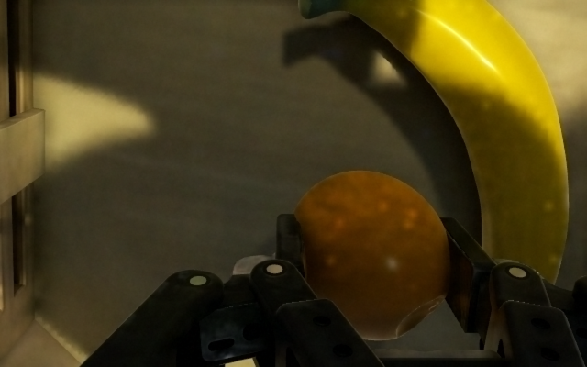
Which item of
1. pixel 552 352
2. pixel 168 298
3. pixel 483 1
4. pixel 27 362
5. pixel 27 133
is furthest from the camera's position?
pixel 27 362

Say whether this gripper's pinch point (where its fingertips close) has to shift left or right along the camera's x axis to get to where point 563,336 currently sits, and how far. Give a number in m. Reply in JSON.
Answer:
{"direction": "right", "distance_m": 0.026}

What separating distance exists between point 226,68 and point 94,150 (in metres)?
0.072

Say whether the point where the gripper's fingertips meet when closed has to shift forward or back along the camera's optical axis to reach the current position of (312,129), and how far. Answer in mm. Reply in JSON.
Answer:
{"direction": "forward", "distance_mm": 47}

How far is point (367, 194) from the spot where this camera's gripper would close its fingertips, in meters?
0.031

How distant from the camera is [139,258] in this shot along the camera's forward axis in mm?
241

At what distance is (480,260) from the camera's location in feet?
0.439

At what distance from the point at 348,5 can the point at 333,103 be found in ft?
0.158

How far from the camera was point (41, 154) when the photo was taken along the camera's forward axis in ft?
0.714

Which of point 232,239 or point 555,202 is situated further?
point 232,239

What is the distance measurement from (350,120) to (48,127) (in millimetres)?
135

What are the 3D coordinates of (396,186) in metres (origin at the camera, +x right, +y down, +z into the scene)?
(0.031, 0.001, 0.148)

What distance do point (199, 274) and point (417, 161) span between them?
0.448ft

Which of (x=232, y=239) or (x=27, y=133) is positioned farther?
(x=232, y=239)

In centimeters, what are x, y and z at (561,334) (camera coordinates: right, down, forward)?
(5.0, 2.8, 9.1)

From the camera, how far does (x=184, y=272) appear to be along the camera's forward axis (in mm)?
118

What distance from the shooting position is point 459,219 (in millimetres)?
234

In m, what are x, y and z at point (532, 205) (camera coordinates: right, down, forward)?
(0.094, 0.009, 0.191)

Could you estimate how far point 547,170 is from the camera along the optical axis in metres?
0.185

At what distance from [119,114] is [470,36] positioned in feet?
0.482

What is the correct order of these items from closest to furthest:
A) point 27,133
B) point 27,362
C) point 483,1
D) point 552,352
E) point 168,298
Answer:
1. point 552,352
2. point 168,298
3. point 483,1
4. point 27,133
5. point 27,362

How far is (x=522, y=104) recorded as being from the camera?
0.175 m

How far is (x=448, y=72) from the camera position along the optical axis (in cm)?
17.7

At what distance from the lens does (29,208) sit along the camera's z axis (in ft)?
0.744

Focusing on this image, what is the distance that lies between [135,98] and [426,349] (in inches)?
7.67

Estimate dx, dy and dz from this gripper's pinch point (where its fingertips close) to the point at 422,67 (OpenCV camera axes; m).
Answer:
(0.024, -0.062, 0.011)

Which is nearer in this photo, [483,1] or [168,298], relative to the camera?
[168,298]
